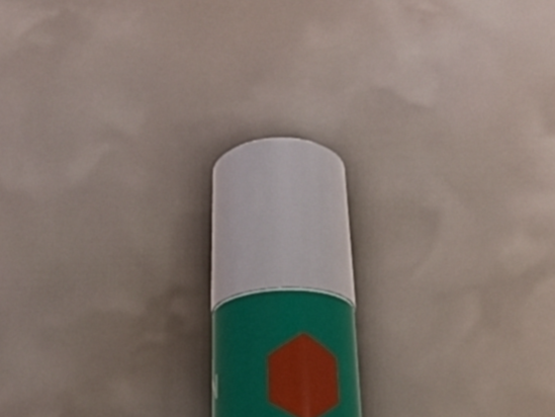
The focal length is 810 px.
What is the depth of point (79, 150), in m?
0.13
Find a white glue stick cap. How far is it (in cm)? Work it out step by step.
Position in the image: (263, 225)
Opposite edges: (212, 227), (348, 224)
Apparent size = √((348 - 212)² + (227 - 224)²) = 136 px
Physical size ≈ 1.8 cm
Distance = focal length · physical size / apparent size = 810 · 1.8 / 136 = 10.7 cm
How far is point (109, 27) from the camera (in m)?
0.14
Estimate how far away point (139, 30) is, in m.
0.14
